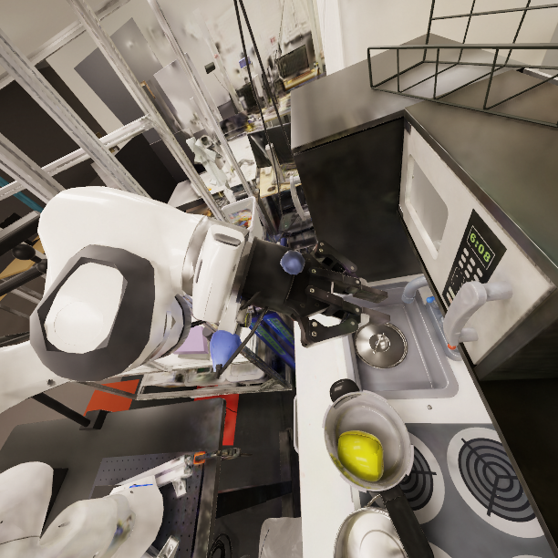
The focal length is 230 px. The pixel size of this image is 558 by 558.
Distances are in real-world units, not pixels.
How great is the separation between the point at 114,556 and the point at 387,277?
0.942m

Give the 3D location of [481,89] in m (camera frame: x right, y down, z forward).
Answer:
(0.229, -0.214, 0.261)

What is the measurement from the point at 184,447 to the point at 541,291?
99.6 cm

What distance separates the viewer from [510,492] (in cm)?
31.2

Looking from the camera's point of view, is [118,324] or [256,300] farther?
[256,300]

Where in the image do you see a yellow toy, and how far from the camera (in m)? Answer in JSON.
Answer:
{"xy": [362, 461], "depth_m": 0.334}

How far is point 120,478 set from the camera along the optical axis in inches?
30.55

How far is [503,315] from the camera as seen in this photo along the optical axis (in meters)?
0.179

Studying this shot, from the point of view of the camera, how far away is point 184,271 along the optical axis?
207 millimetres

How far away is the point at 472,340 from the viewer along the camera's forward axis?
22.5cm

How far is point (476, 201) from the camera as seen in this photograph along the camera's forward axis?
7.33 inches

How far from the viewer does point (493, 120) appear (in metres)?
0.221

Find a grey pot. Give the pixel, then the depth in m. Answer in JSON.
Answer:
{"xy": [415, 542], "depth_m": 0.265}

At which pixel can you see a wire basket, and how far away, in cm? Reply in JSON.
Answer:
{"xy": [462, 46], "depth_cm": 21.7}

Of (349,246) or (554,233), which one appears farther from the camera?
(349,246)

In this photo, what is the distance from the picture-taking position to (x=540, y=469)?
186 millimetres

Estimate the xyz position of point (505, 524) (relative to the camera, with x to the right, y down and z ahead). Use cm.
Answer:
(29.8, 32.5, 29.8)

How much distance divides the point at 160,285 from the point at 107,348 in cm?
6.3

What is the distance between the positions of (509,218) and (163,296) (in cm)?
27.8

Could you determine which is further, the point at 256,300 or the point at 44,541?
the point at 44,541
